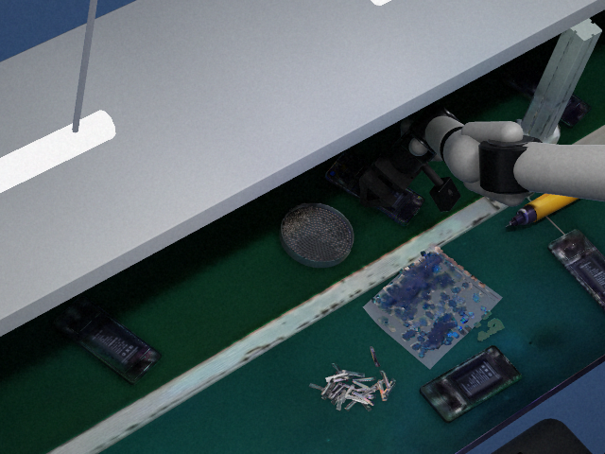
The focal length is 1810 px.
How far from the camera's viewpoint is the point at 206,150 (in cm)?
241.4

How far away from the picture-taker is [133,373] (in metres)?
2.69

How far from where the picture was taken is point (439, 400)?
2.77 meters

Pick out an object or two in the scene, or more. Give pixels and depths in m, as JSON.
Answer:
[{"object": "round mesh tray", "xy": [314, 230], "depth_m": 2.918}, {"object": "upright post", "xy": [581, 35], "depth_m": 2.746}, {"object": "blotchy square sheet", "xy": [420, 298], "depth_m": 2.888}]

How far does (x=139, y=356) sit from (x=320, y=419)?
0.29 meters

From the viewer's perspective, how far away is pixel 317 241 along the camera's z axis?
2.90m

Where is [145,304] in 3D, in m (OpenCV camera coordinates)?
(-0.242, 0.118, 2.779)

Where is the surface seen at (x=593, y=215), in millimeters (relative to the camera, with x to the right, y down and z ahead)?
(492, -20, 3072)

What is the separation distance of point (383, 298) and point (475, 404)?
0.23m

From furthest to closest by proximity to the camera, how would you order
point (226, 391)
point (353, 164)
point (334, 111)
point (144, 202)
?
point (353, 164) > point (226, 391) > point (334, 111) > point (144, 202)

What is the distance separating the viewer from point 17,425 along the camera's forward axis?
8.558ft

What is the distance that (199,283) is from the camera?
2.82m

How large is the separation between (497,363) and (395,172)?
34.4 centimetres

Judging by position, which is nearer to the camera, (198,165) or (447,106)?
(198,165)

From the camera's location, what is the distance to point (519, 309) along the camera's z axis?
2919mm

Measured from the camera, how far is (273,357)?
2.77 meters

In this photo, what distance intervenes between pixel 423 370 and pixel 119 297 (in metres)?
0.48

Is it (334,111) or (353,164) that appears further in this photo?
(353,164)
